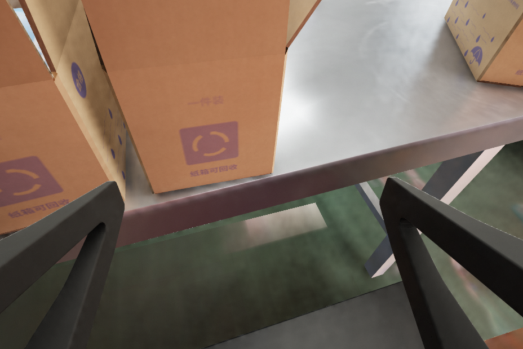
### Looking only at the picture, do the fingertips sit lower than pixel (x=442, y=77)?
yes

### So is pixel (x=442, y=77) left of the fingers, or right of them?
right

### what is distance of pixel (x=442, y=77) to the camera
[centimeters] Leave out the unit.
31.6

